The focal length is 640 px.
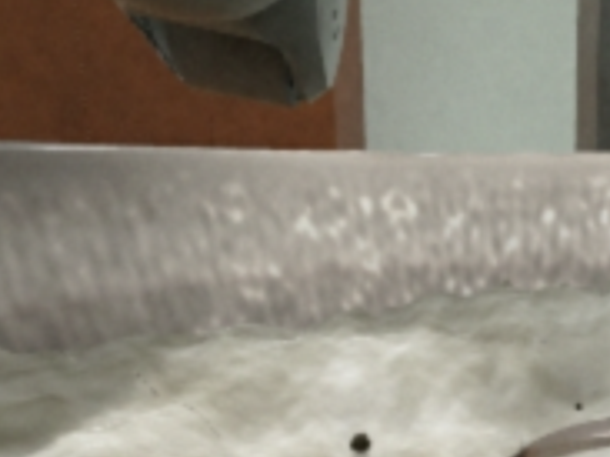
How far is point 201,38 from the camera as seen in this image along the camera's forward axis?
0.343 meters

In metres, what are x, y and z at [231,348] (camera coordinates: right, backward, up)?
(-0.010, -0.105, -0.019)

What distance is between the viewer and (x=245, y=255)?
127 mm

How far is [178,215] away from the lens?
125 millimetres

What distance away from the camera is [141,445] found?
0.249ft

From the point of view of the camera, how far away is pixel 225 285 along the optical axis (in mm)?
124

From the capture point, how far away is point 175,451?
7.8 centimetres

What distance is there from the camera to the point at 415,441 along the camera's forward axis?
8.2cm

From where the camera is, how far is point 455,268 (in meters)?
0.131

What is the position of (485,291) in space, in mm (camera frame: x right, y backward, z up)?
(37, -125, -13)

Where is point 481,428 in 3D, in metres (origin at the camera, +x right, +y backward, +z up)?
(0.024, -0.083, -0.028)

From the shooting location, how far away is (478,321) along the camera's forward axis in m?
0.112
